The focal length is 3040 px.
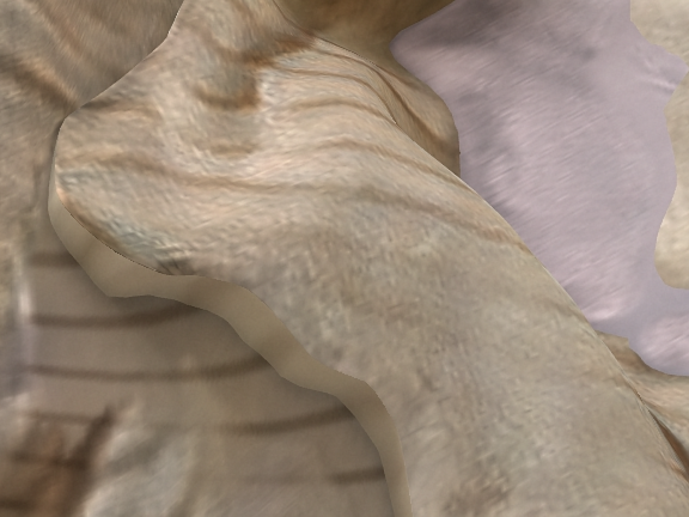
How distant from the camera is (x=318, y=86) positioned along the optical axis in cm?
92.4

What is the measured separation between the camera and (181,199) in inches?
34.76

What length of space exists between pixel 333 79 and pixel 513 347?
0.336ft

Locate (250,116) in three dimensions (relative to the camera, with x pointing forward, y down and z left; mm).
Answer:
(913, -42, 28)

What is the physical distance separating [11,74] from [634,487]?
0.22m

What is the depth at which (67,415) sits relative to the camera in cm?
85.5

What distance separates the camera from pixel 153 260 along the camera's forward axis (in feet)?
2.81

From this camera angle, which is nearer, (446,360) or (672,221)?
(446,360)

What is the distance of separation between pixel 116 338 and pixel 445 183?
4.60 inches

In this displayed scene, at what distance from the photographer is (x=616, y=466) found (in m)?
0.89

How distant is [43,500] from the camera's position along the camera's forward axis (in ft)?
2.78

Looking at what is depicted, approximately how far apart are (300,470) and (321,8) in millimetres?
176

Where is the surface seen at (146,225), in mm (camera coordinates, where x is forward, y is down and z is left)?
(871, -9, 57)

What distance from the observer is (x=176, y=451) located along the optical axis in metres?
0.86

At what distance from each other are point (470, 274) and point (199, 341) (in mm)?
86

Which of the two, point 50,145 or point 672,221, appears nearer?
point 50,145

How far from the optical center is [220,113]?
0.91m

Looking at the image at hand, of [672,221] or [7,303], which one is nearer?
[7,303]

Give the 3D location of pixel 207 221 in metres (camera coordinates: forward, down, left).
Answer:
(0.877, -0.011, 0.039)

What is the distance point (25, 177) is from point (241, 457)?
102 mm

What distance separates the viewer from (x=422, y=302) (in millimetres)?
888
